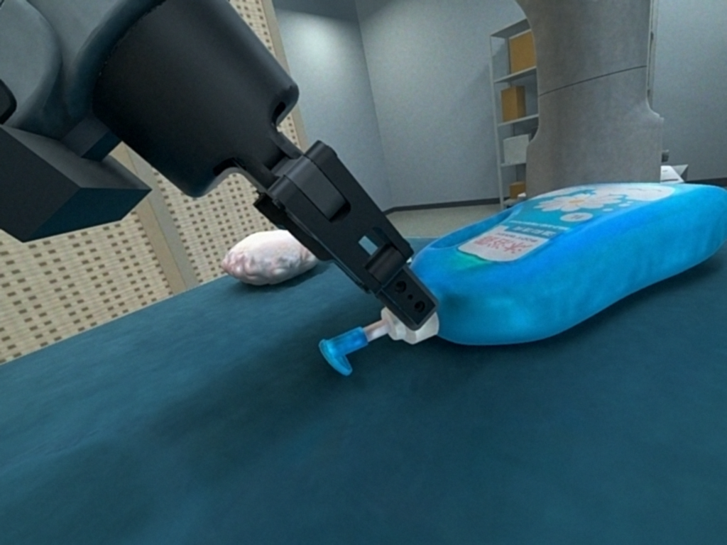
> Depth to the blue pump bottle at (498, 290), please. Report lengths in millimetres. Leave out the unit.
177
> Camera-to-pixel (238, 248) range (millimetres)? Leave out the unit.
420
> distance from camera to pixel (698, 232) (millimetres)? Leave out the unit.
204
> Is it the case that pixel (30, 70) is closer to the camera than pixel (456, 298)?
Yes.
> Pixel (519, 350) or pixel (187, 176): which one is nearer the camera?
pixel (187, 176)
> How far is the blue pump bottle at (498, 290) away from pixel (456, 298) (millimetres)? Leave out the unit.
23
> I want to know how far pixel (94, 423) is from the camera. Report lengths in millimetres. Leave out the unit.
219
